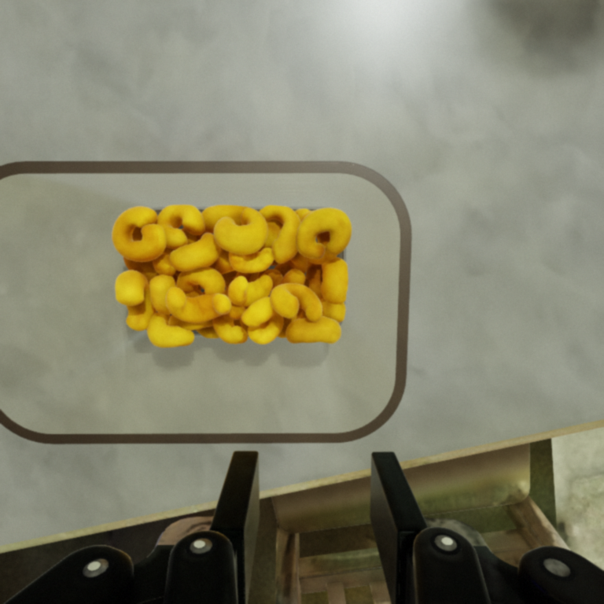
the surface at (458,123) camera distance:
288 millimetres
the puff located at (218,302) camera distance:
251 millimetres
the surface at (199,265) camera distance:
257 millimetres
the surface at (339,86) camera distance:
284 millimetres
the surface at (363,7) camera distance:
277 millimetres
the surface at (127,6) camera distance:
276 millimetres
